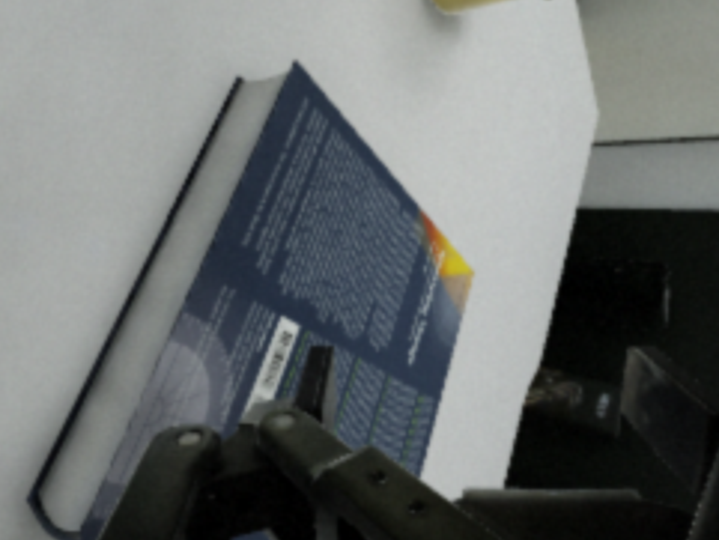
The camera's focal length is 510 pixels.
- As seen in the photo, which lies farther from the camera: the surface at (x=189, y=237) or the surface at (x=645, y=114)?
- the surface at (x=645, y=114)
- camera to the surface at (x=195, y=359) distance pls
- 0.199 meters
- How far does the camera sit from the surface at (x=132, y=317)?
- 0.214 meters
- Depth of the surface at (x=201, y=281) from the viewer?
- 0.198 meters
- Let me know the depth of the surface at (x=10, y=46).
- 0.177 meters
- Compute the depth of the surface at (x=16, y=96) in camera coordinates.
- 0.180 meters
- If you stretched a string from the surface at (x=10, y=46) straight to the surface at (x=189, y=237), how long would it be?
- 0.091 meters
